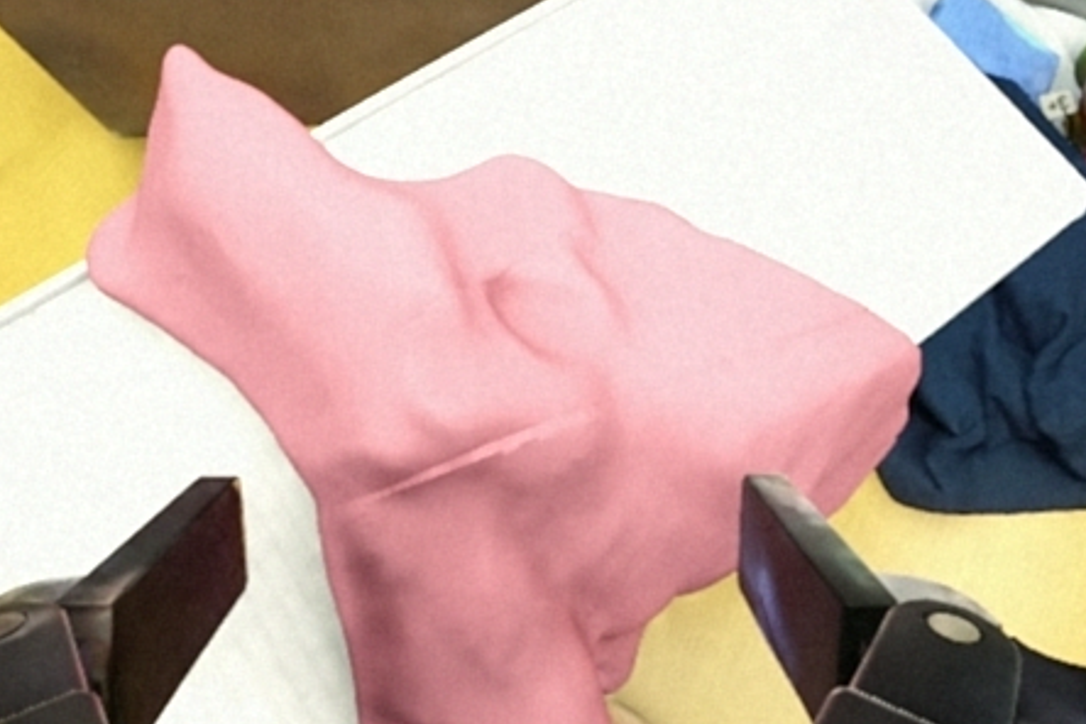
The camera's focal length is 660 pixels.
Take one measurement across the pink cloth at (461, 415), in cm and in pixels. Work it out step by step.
Physical size: about 13.5 cm
Edges: (352, 677), (562, 175)
Size in the image = sqrt((562 - 352)^2 + (677 - 175)^2) = 544 px
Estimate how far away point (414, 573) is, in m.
0.15
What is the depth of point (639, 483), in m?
0.16
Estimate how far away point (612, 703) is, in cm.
39.4
